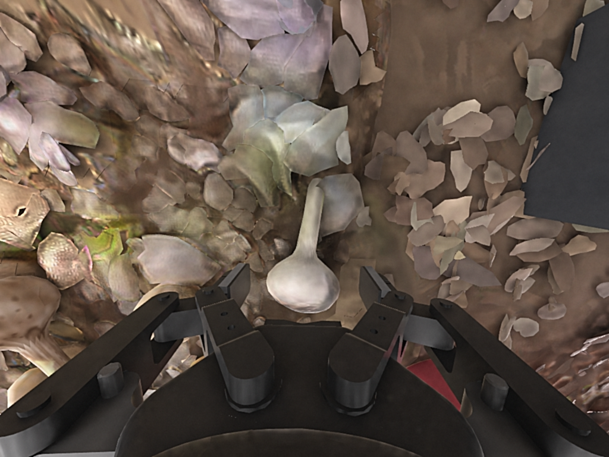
the spot at (x=542, y=28) L/R of the fingertips ... Right.
the spot at (x=577, y=190) left/right from fingers ... Right 19.0 centimeters.
the spot at (x=166, y=95) side relative to gripper (left/right) ... Left.
axial distance tip to the spot at (x=166, y=95) ... 0.7 centimeters.
tool-frame up/down offset to the spot at (x=577, y=190) ... Up 6.1 centimeters.
depth reading for the spot at (x=577, y=190) ... 14.1 centimeters.
